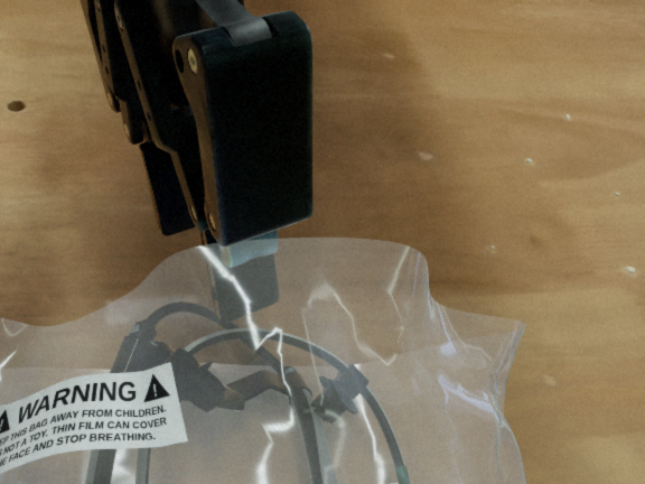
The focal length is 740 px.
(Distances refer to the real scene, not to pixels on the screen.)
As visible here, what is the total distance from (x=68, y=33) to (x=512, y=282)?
0.985 feet

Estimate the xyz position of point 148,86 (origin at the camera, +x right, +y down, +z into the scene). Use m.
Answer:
(-0.048, -0.042, 0.200)

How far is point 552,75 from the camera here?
0.503m

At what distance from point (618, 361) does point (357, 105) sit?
0.669 feet

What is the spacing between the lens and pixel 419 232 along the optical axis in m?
0.379

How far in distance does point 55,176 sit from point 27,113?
5.2cm

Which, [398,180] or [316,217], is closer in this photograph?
[316,217]

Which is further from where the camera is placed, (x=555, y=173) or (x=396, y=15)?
(x=396, y=15)

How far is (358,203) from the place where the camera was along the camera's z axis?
386 mm

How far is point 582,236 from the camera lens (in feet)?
1.306

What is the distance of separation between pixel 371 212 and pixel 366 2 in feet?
0.700

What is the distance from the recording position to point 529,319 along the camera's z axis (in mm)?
352

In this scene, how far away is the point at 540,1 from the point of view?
573 mm

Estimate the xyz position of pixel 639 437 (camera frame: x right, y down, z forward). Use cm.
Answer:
(13.4, 8.3, 31.8)

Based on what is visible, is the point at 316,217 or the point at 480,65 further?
the point at 480,65

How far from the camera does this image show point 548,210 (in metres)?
0.408

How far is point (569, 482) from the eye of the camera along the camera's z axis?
0.977ft

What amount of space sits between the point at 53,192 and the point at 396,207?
0.174 metres

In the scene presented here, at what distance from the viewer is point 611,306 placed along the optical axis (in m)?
0.367

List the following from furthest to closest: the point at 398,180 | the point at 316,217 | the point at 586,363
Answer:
the point at 398,180, the point at 316,217, the point at 586,363

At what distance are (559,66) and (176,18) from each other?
1.286ft

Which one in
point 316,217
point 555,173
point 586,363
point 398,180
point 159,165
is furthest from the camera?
point 555,173

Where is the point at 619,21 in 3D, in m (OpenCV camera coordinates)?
(0.225, -0.167, 0.571)
